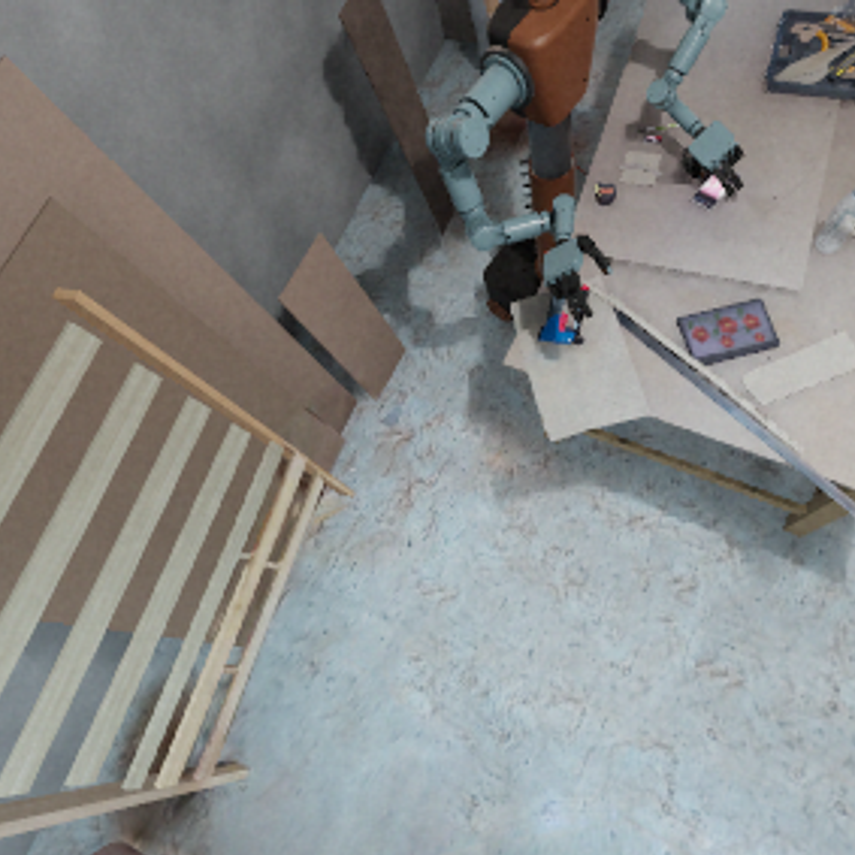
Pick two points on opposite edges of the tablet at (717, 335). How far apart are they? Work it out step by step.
Real size ≈ 24.3 cm
Edge pixels: (685, 343), (770, 322)
Size in pixels = √((770 − 685)² + (343 − 322)²) = 88 px
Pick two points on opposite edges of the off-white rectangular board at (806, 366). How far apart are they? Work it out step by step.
Real size ≈ 31.9 cm
Edge pixels: (748, 392), (854, 346)
Size in pixels = √((854 − 748)² + (392 − 346)²) = 116 px
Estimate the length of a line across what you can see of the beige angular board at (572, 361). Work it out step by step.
Real size ≈ 30.2 cm
Edge pixels: (529, 376), (625, 344)
Size in pixels = √((625 − 529)² + (376 − 344)²) = 101 px
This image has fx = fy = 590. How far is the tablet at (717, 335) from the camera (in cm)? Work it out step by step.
Distance = focal length × real size ÷ size in pixels = 590 × 24.3 ÷ 88 = 162.9 cm
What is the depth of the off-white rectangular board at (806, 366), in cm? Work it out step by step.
Distance = focal length × real size ÷ size in pixels = 590 × 31.9 ÷ 116 = 162.2 cm
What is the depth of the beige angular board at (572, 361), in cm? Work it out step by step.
Distance = focal length × real size ÷ size in pixels = 590 × 30.2 ÷ 101 = 176.4 cm
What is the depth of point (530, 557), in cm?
242.2
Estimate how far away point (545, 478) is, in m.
2.52
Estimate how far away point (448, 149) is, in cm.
150.6
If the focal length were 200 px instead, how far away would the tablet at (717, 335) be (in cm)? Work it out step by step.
Distance = focal length × real size ÷ size in pixels = 200 × 24.3 ÷ 88 = 55.2 cm
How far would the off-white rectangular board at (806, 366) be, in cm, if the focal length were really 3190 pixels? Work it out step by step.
Distance = focal length × real size ÷ size in pixels = 3190 × 31.9 ÷ 116 = 877.2 cm
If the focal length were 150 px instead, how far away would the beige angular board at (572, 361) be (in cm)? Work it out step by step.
Distance = focal length × real size ÷ size in pixels = 150 × 30.2 ÷ 101 = 44.9 cm
